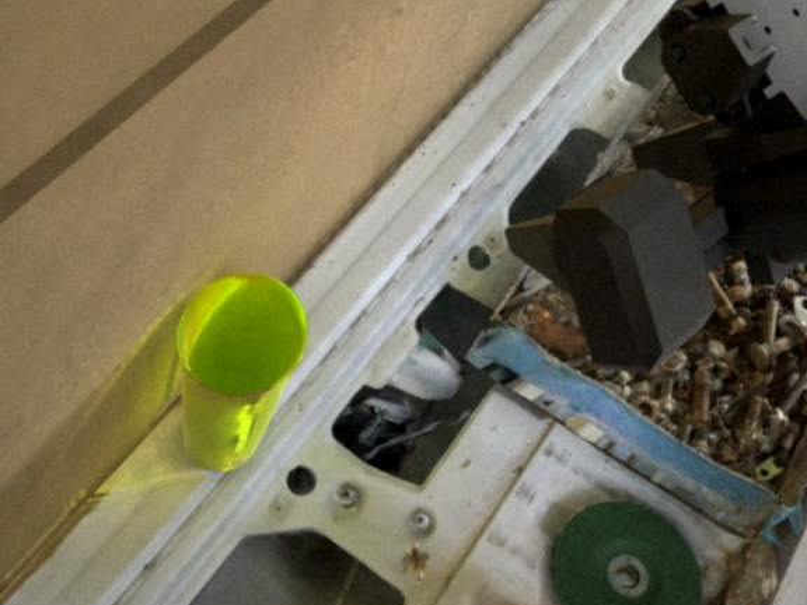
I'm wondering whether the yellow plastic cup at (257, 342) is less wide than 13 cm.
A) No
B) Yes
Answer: B
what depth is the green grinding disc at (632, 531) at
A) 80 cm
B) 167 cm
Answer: A
